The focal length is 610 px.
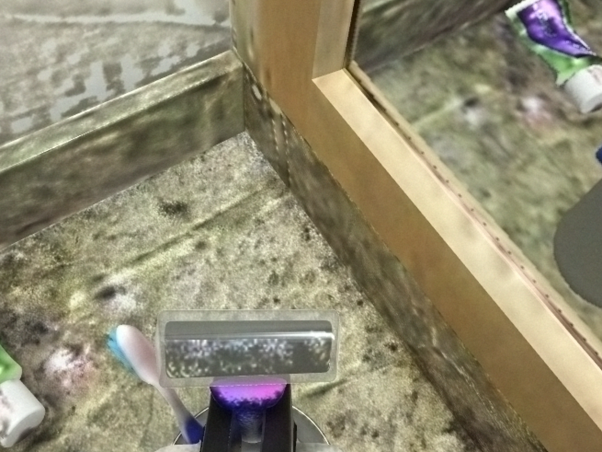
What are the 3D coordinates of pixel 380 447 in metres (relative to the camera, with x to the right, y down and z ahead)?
(0.049, 0.137, 0.380)

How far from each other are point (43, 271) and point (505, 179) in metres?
0.314

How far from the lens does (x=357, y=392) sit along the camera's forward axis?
395 millimetres

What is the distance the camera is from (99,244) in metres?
0.432

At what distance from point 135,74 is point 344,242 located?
6.96 inches

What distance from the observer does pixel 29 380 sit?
0.385m

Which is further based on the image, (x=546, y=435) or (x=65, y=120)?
(x=65, y=120)

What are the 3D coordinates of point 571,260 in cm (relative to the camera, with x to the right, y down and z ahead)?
(10.8, 1.4, 24.8)

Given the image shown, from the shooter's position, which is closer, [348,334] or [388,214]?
[388,214]

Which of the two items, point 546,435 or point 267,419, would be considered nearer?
point 267,419

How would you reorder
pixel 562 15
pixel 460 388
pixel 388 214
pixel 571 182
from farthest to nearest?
pixel 460 388 → pixel 388 214 → pixel 571 182 → pixel 562 15

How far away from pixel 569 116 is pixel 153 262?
29.8 centimetres

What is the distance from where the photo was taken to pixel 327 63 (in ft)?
1.071

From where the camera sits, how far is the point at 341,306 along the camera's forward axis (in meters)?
0.422

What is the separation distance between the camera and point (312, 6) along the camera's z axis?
0.301 m

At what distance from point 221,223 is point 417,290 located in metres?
0.162

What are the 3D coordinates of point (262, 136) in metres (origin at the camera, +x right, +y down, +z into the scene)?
(-0.029, -0.067, 0.459)

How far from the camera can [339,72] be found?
0.329m

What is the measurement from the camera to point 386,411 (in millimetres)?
391

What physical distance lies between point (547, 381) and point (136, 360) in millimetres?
180

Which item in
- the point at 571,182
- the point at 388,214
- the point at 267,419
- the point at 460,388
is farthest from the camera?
the point at 460,388

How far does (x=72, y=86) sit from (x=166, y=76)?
2.57 inches

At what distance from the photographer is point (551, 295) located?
0.883 feet
